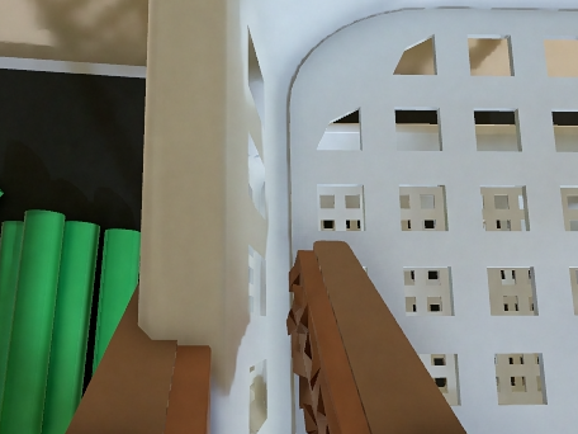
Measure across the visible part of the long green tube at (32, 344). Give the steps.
Physical size ≈ 3.0 cm
Opposite edges: (9, 342), (50, 347)
Size in pixels = √((50 − 9)² + (347 − 342)²) = 41 px
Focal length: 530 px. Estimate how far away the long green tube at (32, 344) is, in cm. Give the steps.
Distance from the camera = focal length × physical size / size in pixels = 530 × 3.0 / 41 = 38.8 cm
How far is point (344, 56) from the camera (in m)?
0.094
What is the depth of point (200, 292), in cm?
4.8
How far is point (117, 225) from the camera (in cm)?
46.5
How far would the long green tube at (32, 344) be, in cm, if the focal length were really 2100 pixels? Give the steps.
Distance from the camera = focal length × physical size / size in pixels = 2100 × 3.0 / 41 = 153.7 cm
